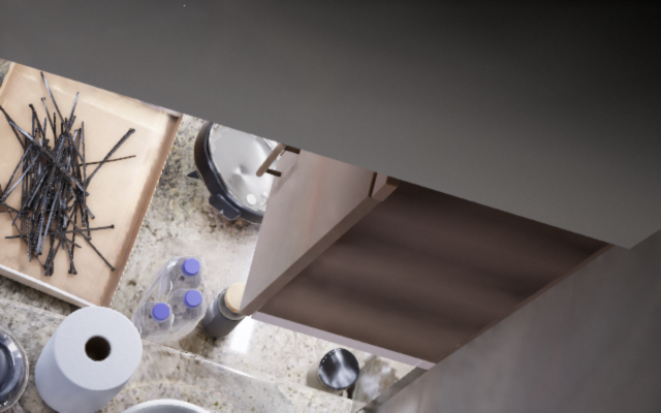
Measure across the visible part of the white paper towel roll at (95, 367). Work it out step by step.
Actual size ~ 14.7 cm
Edges: (52, 335), (122, 388)
Size in the image = sqrt((122 - 52)**2 + (388 - 335)**2) = 88 px
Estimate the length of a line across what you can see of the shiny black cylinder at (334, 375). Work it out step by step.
Actual size ~ 7.0 cm
Edges: (320, 358), (345, 389)
Size in the image = sqrt((345 - 320)**2 + (389 - 358)**2) = 40 px
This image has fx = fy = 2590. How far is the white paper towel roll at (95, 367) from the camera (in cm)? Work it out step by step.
Distance from the camera = focal length * actual size / size in the image = 2590 * 14.7 / 88 = 432.6 cm
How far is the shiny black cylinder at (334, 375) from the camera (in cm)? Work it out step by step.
Distance from the camera = focal length * actual size / size in the image = 2590 * 7.0 / 40 = 453.2 cm
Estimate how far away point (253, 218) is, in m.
4.637
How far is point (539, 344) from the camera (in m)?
3.487
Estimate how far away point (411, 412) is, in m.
4.177
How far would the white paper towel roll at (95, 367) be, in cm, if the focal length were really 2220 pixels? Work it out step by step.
Distance from the camera = focal length * actual size / size in the image = 2220 * 14.7 / 88 = 370.8 cm
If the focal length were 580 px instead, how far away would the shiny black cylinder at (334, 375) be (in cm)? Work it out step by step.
Distance from the camera = focal length * actual size / size in the image = 580 * 7.0 / 40 = 101.5 cm
